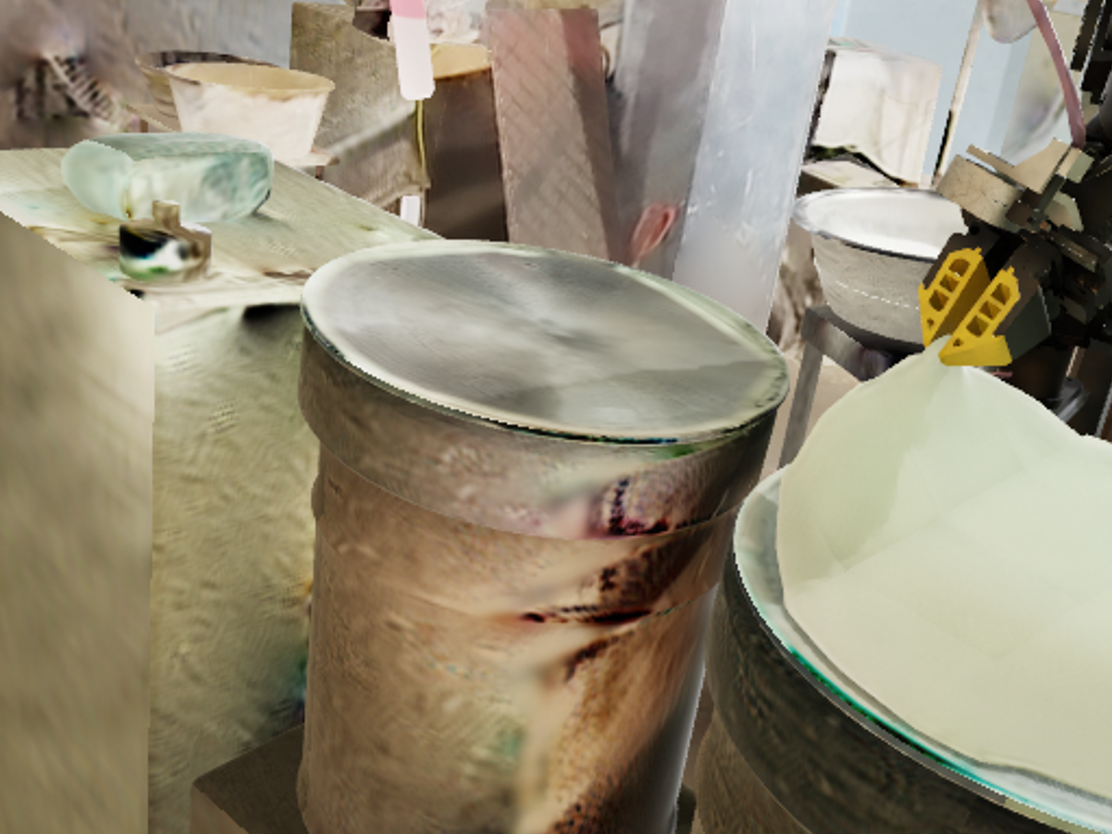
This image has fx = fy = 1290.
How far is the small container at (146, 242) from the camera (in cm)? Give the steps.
True size ≈ 7.8 cm
Edge pixels: (119, 241), (210, 241)
Apparent size = 210 - 119 = 91 px
Depth = focal length × true size / apparent size = 1290 × 7.8 / 91 = 110.6 cm
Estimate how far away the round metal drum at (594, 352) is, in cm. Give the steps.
True size ≈ 37.9 cm
Edge pixels: (300, 294), (789, 391)
Apparent size = √((789 - 300)² + (391 - 294)²) = 499 px
Depth = focal length × true size / apparent size = 1290 × 37.9 / 499 = 98.0 cm
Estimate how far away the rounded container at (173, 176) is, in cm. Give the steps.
True size ≈ 20.7 cm
Edge pixels: (63, 176), (271, 176)
Apparent size = 271 - 63 = 208 px
Depth = focal length × true size / apparent size = 1290 × 20.7 / 208 = 128.4 cm
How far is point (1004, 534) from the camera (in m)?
0.756
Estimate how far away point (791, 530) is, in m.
0.694
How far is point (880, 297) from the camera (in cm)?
205.6
